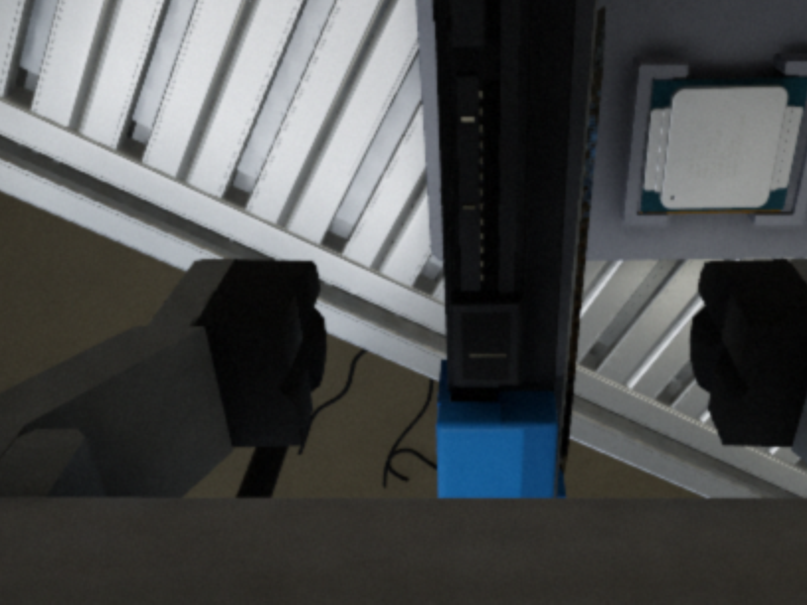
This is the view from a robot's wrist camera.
Is the breadth of the silver cpu at (750,117) smaller than 4.6 inches?
Yes
